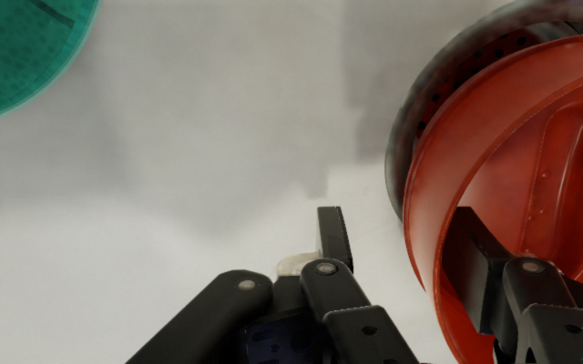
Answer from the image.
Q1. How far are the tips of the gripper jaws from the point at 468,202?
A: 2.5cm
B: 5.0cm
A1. B

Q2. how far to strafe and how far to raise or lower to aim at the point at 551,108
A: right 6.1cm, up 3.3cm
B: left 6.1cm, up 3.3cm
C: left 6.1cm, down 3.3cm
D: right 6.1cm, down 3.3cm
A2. A

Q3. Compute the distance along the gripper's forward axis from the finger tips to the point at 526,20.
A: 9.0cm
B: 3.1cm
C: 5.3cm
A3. B

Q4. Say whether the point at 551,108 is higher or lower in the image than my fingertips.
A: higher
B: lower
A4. A

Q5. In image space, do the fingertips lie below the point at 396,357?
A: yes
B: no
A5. B

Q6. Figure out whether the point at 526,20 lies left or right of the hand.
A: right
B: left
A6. A

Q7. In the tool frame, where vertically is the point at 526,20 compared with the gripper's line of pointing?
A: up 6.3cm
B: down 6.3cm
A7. A

